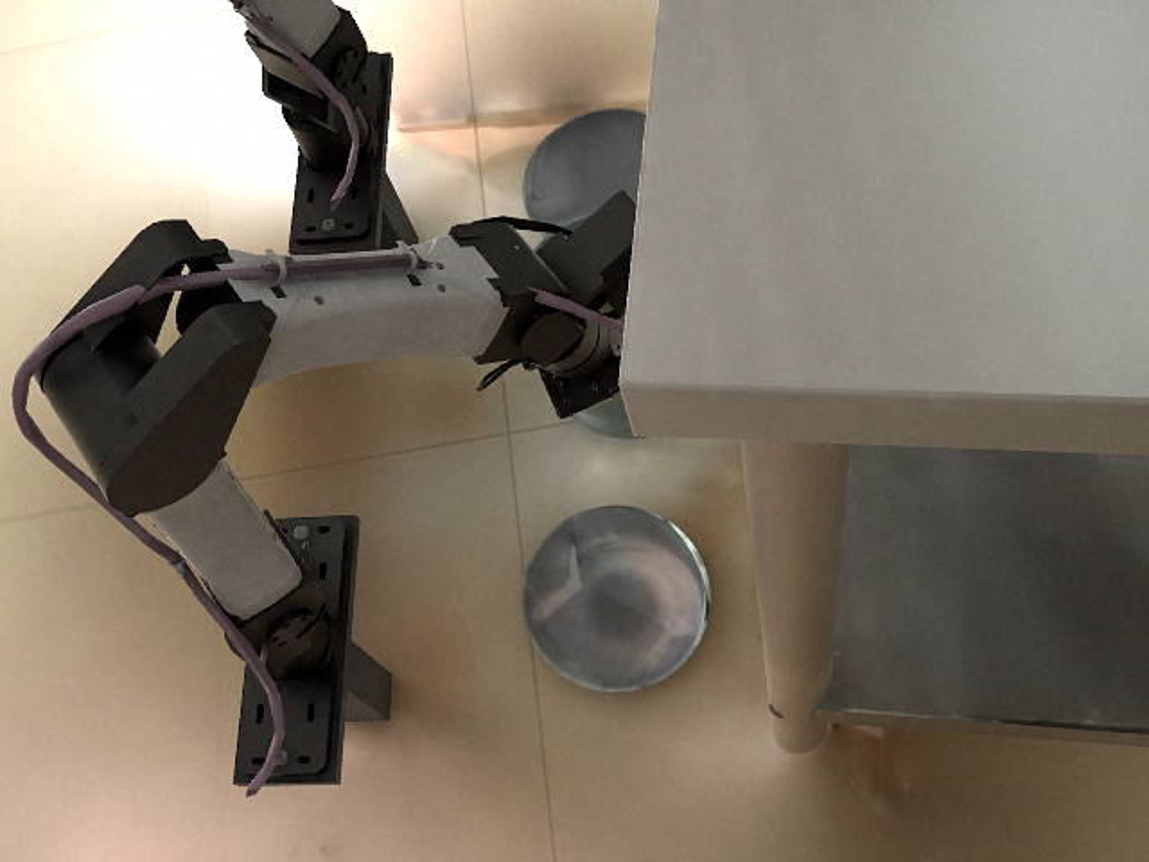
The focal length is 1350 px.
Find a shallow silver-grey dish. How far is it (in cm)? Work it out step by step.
Position in the image: (631, 591)
Edges: (549, 532), (682, 665)
Size in the image = sqrt((682 - 549)**2 + (665 - 532)**2) = 188 px
Physical size ~ 16.7 cm
Depth = focal length * physical size / size in the image = 1350 * 16.7 / 188 = 119.9 cm
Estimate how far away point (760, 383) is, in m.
0.412
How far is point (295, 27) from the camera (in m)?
1.061
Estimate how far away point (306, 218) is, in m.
1.196
